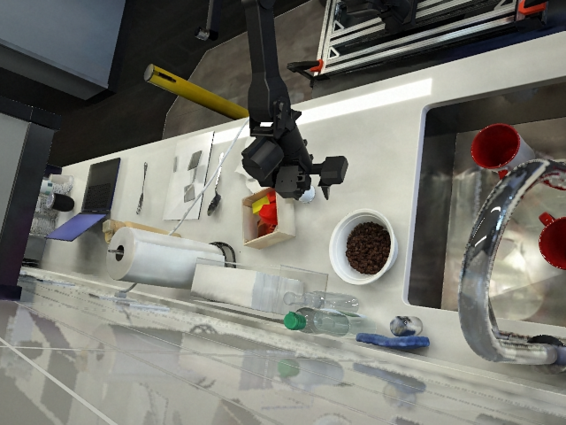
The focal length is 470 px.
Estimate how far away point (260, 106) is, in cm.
85.5
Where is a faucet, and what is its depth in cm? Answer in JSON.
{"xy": [554, 174], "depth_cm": 50.1}
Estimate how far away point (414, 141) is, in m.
0.971
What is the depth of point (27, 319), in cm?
60.0
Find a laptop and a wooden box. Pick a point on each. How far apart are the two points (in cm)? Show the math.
Laptop: pixel (104, 193), depth: about 210.4 cm
Wooden box: pixel (282, 232), depth: about 113.3 cm
Difference in the image plane: about 69.7 cm
Depth difference = 210.4 - 113.3 = 97.1 cm
Total distance = sqrt(difference in the image plane^2 + depth difference^2) = sqrt(69.7^2 + 97.1^2) = 119.5 cm
